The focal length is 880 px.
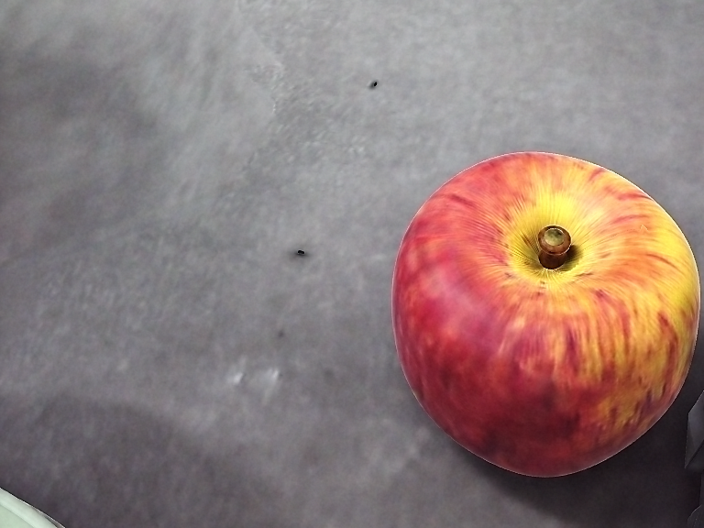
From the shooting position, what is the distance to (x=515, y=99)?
0.962 feet

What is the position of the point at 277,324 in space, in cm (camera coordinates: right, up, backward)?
(-2.2, -1.8, -25.8)

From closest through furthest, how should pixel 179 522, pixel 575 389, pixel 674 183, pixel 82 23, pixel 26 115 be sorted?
pixel 575 389 < pixel 179 522 < pixel 674 183 < pixel 26 115 < pixel 82 23

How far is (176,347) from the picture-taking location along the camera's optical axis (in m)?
0.26

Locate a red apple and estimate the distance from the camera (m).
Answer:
(520,316), 0.178 m

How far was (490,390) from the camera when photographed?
0.594ft

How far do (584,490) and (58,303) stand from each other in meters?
0.16

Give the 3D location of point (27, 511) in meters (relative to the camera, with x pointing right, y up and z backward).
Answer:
(-0.072, -0.055, -0.194)

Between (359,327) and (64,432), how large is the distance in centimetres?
8.8

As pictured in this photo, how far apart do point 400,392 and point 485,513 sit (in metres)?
0.04

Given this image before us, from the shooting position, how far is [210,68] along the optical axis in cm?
31.6

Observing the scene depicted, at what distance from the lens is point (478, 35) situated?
31.0cm

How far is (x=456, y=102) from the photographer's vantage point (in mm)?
295

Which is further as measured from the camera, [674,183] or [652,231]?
[674,183]

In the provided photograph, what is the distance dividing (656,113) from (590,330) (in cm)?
13.6

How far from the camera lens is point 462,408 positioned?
191 mm

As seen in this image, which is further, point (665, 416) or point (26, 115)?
point (26, 115)

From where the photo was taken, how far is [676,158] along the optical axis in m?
0.27
